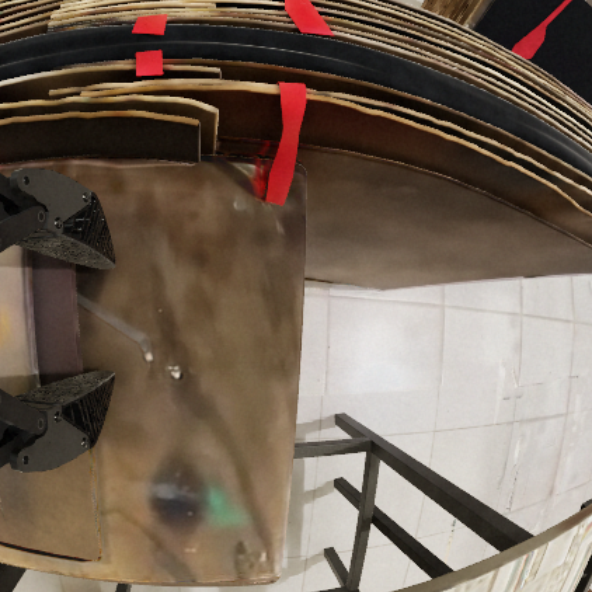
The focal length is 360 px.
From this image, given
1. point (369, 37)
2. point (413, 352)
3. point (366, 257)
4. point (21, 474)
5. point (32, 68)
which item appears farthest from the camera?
point (413, 352)

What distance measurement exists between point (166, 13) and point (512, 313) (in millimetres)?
1398

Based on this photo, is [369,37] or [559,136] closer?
[369,37]

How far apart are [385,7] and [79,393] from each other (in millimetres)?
314

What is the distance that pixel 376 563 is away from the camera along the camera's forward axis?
99.0 cm

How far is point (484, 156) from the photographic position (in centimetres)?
21.4

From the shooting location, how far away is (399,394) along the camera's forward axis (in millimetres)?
1056

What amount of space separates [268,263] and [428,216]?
8.14 inches

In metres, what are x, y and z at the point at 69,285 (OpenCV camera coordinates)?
(-0.126, -0.009, 0.175)

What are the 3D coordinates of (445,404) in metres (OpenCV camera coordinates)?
(0.506, 0.344, 1.098)

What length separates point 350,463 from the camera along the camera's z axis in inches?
39.21

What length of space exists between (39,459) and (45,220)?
84 mm

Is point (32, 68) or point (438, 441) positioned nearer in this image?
point (32, 68)

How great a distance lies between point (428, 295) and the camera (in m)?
1.114

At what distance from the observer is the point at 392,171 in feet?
0.832

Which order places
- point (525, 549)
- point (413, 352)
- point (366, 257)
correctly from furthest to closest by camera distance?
point (413, 352) > point (366, 257) > point (525, 549)

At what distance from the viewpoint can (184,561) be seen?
0.185 m

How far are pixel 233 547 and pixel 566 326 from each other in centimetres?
167.6

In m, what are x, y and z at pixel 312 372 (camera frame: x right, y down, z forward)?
(0.047, 0.212, 0.993)

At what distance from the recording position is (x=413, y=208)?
33.1 cm

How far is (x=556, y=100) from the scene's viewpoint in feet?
0.824

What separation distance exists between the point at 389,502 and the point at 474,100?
115.1cm

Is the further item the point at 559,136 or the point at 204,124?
the point at 559,136
